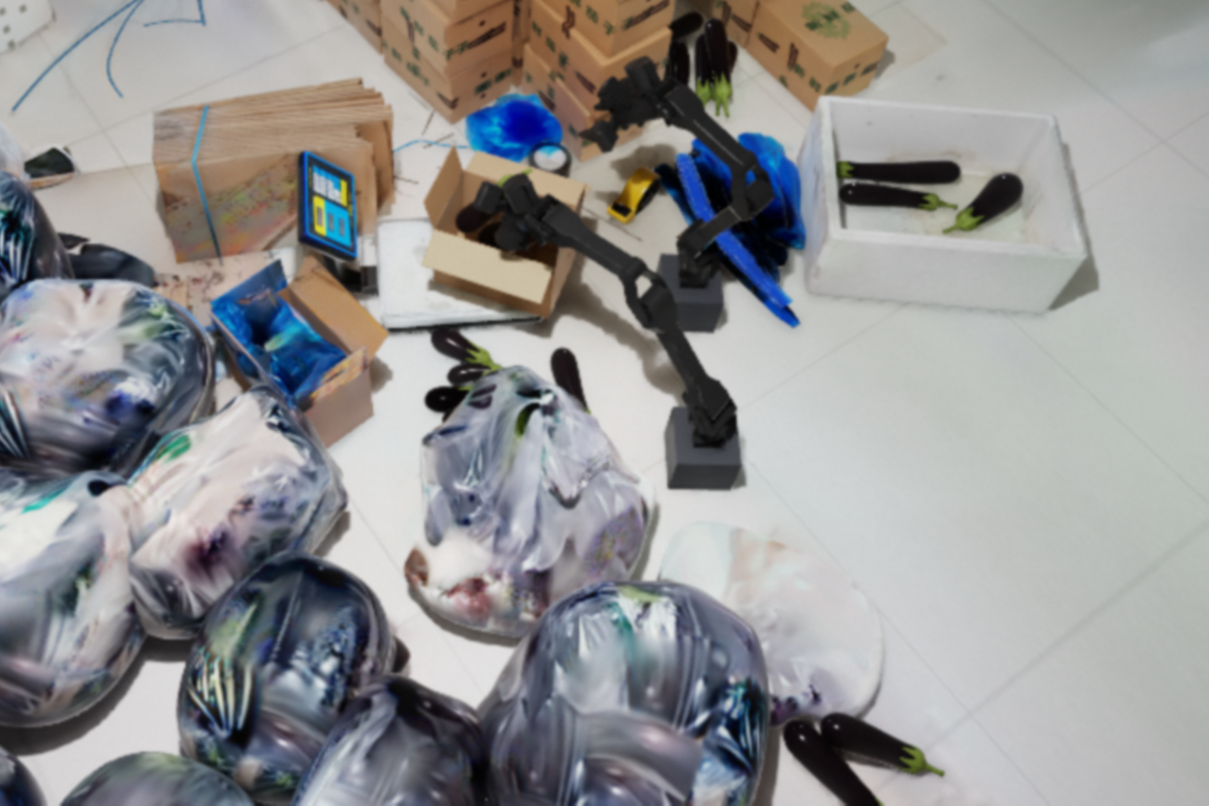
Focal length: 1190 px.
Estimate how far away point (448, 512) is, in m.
2.442
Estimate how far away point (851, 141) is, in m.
3.080
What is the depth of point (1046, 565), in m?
2.578
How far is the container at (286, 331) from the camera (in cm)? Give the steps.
Physical span ≈ 41.4 cm
Opposite edges: (239, 284), (370, 415)
Apparent span = √((370 − 239)² + (415 − 284)²) = 185 px
Distance from the camera = focal length × physical span ÷ apparent span = 1190 × 41.4 ÷ 185 = 266.3 cm
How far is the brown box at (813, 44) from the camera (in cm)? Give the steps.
Physical span ≈ 27.2 cm
Opposite edges: (779, 82), (850, 4)
Apparent span = √((850 − 779)² + (82 − 4)²) = 105 px
Distance from the camera = focal length × physical span ÷ apparent span = 1190 × 27.2 ÷ 105 = 308.3 cm
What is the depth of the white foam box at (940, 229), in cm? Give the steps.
Physical span ≈ 50.7 cm
Opposite edges: (934, 305), (950, 105)
Apparent span = √((950 − 934)² + (305 − 105)²) = 201 px
Distance from the camera = focal length × physical span ÷ apparent span = 1190 × 50.7 ÷ 201 = 300.2 cm
